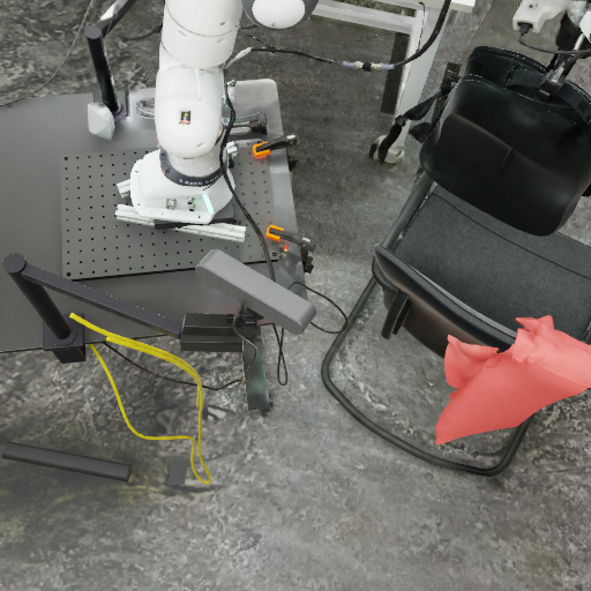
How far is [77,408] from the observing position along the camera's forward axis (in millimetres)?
2183

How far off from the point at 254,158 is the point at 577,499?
138.3 centimetres

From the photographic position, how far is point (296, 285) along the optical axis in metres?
1.554

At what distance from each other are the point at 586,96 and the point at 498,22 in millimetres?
1704

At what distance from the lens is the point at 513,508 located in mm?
2140

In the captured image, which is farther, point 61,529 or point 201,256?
point 61,529

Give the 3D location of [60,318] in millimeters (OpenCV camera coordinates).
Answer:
(-442, 42, 1388)

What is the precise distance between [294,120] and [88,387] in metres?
1.153

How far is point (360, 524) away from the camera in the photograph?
6.893 ft

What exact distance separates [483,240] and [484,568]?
922mm

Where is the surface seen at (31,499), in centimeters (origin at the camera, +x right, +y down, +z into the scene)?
(-74.4, 57.4, 208.0)

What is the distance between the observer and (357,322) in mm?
2329

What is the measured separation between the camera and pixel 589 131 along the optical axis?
1.268 m

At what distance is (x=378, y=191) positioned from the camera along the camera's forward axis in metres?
2.511

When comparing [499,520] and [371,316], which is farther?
[371,316]

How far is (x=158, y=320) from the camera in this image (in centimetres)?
115.1

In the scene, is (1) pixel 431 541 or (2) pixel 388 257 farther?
(1) pixel 431 541
